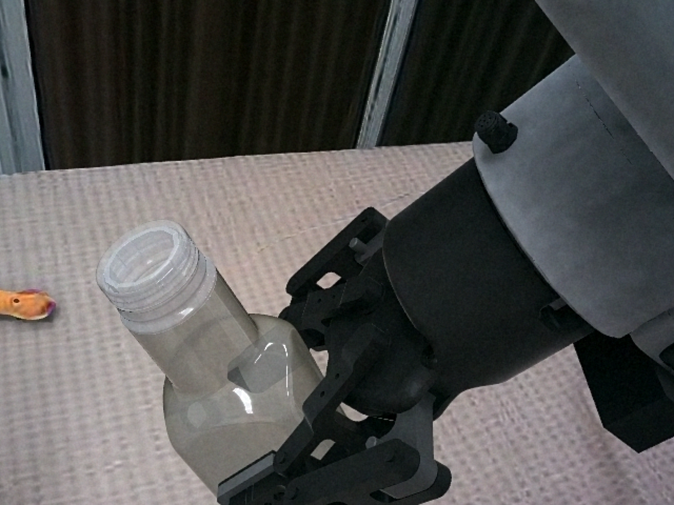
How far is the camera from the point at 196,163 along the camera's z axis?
0.735 metres

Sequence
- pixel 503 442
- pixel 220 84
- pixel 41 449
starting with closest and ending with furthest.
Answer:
1. pixel 41 449
2. pixel 503 442
3. pixel 220 84

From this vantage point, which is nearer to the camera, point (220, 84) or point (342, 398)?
point (342, 398)

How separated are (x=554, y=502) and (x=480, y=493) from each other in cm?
5.5

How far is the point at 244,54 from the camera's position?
0.947m

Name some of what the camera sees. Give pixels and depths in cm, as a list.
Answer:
- clear bottle cap (125, 258): 26.9 cm
- translucent bottle (236, 381): 29.1 cm

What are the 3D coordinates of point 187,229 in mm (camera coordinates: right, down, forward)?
(-133, -20, 669)

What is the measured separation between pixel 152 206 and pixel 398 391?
0.466m

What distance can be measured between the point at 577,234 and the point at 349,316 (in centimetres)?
11.5

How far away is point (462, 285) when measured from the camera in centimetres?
24.7

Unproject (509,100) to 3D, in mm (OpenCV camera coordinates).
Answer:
(223, -197, 982)

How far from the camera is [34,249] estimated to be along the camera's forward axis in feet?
2.037

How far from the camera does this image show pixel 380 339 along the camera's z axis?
11.04 inches

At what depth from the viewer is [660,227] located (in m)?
0.215

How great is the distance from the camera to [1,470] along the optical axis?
0.485 m

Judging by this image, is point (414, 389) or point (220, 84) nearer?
point (414, 389)

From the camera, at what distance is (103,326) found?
0.579 metres

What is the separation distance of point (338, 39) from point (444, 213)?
30.23 inches
